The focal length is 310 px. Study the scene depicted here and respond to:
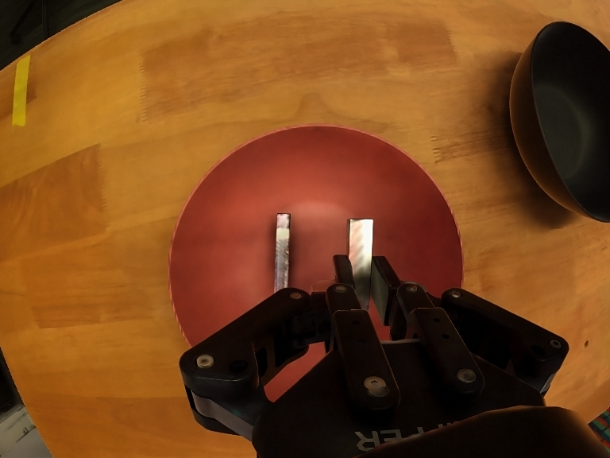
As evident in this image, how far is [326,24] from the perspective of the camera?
0.219 meters

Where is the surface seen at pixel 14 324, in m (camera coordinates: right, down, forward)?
(-0.320, 0.104, 0.230)

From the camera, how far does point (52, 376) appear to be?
0.769 feet

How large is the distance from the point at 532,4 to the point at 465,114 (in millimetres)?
192

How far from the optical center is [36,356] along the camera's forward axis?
23.3 centimetres

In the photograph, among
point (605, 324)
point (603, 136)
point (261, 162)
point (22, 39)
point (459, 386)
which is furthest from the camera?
point (22, 39)

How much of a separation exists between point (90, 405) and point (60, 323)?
93 mm

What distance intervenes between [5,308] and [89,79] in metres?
0.264

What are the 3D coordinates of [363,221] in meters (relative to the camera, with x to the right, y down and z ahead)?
(0.031, -0.004, 0.164)

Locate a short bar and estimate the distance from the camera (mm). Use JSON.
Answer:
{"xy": [282, 241], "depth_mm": 213}

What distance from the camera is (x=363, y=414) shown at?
6.4 cm

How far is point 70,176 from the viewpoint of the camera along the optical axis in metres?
0.223

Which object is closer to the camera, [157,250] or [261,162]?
[261,162]

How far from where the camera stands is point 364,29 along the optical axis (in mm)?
220

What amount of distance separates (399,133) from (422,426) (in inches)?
8.21

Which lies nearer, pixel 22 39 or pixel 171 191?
pixel 171 191

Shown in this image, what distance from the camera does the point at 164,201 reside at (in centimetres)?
22.6

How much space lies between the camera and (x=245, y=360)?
81mm
